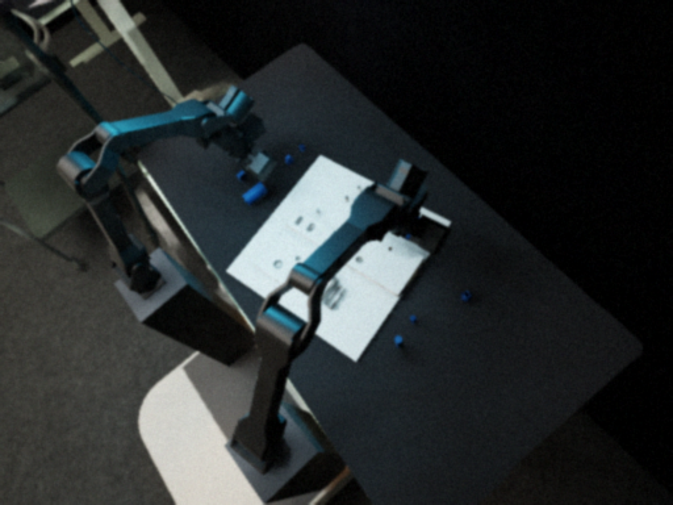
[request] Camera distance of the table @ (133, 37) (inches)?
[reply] 78.2 in from the camera.
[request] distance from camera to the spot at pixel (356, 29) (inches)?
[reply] Estimated at 68.6 in.
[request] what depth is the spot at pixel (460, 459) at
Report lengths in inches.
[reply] 33.8 in.
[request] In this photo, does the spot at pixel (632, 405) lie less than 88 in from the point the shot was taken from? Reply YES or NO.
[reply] YES
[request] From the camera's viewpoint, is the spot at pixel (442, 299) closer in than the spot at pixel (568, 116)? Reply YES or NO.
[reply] YES
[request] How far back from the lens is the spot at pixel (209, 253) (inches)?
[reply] About 44.8 in from the camera.
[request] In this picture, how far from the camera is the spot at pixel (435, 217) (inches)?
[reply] I'd estimate 41.9 in.
